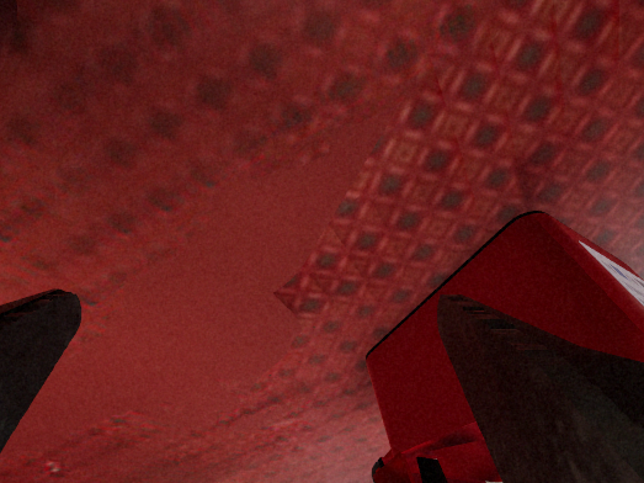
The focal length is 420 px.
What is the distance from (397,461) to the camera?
0.247m

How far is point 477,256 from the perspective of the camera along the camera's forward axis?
0.822 ft

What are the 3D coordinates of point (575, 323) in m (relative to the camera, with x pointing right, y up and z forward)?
(0.111, -0.036, 0.194)

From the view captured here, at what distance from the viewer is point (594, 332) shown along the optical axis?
0.186 metres

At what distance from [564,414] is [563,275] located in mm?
185

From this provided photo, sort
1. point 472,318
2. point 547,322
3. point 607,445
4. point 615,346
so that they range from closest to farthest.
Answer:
point 607,445, point 472,318, point 615,346, point 547,322

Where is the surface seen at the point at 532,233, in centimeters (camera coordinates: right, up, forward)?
(11.0, 0.5, 22.8)

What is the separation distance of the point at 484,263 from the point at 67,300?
8.60 inches

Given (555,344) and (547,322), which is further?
(547,322)

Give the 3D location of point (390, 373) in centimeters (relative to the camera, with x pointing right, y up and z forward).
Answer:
(4.3, -8.4, 27.4)

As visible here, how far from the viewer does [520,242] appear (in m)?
0.231

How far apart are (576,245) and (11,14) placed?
25.5 cm

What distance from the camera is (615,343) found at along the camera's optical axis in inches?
7.05

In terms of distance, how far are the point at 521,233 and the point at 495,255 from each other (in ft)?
0.059

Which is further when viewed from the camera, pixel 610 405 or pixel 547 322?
pixel 547 322

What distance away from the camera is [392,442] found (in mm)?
256

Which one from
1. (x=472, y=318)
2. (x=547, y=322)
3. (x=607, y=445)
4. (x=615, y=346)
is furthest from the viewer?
(x=547, y=322)

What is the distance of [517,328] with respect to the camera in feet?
0.204

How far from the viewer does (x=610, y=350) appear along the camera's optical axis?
17.9cm

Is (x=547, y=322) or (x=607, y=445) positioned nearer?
(x=607, y=445)

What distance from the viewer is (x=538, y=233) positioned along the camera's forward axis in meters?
0.226

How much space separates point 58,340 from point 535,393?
0.075m
